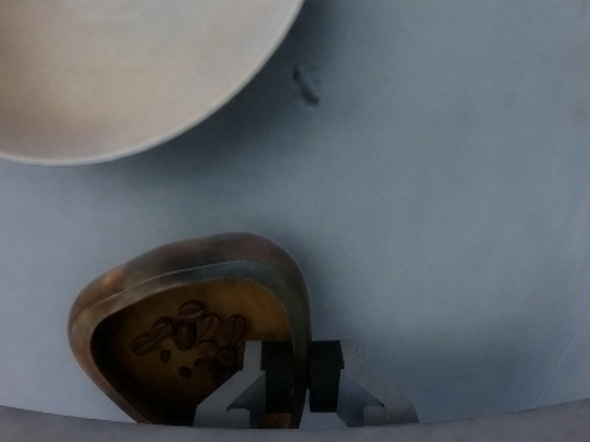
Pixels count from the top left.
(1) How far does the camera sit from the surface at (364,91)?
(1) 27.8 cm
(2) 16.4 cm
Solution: 2
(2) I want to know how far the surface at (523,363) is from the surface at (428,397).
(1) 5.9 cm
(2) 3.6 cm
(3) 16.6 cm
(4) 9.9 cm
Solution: 1
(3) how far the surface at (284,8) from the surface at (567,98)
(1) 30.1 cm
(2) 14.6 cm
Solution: 2
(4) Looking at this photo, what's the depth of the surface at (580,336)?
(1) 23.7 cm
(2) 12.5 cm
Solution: 1
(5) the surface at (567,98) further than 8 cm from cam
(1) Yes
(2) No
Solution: 1
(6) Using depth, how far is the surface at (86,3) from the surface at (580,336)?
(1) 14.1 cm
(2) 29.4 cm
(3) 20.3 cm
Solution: 2
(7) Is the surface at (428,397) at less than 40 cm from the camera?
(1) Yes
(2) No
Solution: 1
